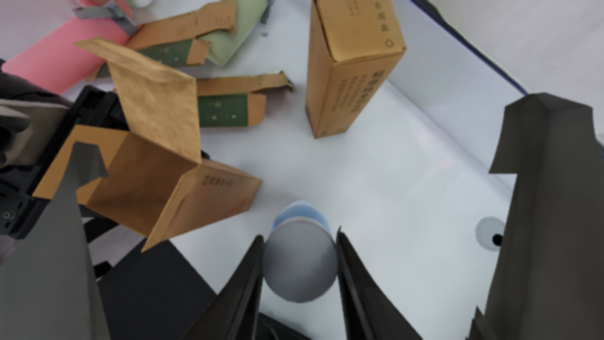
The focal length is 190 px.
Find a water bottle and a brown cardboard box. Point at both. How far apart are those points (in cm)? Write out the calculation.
Water bottle: pixel (309, 238), depth ≈ 10.4 cm
Brown cardboard box: pixel (171, 171), depth ≈ 19.2 cm
Difference in the image plane ≈ 14.4 cm
Depth difference = 19.2 - 10.4 = 8.8 cm
Total distance = √(difference in the image plane² + depth difference²) = √(14.4² + 8.8²) = 16.9 cm
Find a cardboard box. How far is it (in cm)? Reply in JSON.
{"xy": [171, 48], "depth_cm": 30.8}
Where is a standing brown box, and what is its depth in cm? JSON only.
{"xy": [343, 29], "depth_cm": 14.7}
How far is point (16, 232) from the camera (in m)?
0.32
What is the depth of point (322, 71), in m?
0.18
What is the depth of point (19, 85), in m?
0.17
